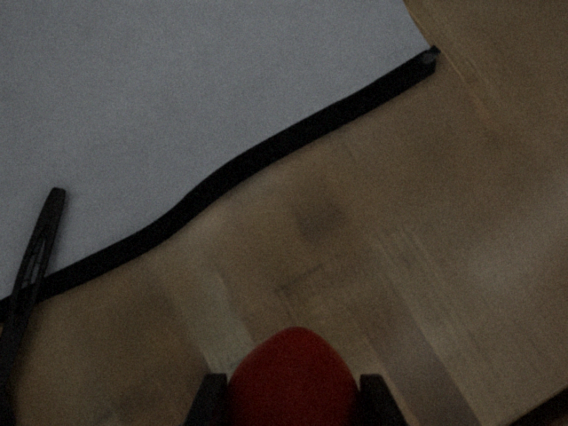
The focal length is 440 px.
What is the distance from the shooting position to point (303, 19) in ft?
0.850

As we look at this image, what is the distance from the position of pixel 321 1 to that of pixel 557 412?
260 mm

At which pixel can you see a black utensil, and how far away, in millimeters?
(10, 339), 229 millimeters

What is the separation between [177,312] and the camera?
236 millimetres

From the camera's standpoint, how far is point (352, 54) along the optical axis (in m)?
0.253

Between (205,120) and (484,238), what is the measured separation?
0.547 feet

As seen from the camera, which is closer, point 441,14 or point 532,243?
point 532,243

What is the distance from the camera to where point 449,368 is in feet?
0.734

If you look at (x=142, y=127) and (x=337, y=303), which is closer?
(x=337, y=303)

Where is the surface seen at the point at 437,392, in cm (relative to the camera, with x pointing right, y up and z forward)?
(7.8, -9.1, 22.2)

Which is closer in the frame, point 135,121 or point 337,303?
point 337,303

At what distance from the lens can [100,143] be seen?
0.252 meters

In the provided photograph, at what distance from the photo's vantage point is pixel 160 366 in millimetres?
232

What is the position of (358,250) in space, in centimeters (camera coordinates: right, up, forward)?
(4.0, -2.0, 23.6)

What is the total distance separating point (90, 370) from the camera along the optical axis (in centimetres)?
23.3

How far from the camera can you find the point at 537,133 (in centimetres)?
24.2

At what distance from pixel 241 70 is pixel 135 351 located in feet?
0.550

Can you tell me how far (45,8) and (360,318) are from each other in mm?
263
